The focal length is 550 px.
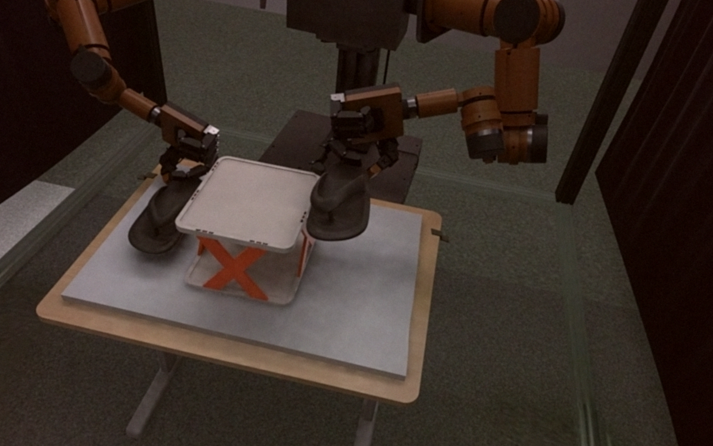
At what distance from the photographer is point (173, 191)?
1330 millimetres

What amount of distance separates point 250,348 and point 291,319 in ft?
0.34

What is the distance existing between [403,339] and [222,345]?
0.37 m

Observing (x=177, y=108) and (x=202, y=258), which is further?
(x=177, y=108)

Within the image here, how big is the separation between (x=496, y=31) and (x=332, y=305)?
0.78 m

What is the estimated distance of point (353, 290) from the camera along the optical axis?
122.2 centimetres

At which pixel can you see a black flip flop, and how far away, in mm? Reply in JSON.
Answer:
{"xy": [351, 213], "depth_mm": 1037}

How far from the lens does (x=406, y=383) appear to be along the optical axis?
107.7 centimetres

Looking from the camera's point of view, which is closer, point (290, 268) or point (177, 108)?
point (290, 268)

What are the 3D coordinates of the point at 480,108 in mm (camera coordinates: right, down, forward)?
(258, -238, 1136)

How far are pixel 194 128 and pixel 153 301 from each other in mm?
429

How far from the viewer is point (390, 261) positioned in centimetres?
130.4

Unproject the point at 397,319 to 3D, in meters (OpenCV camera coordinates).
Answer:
(0.088, 0.207, 1.174)

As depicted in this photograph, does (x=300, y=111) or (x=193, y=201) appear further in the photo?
(x=300, y=111)

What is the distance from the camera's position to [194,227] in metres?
1.07

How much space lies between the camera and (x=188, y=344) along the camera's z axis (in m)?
1.09

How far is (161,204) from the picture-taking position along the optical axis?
50.92 inches

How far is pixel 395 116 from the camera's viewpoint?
3.843 ft
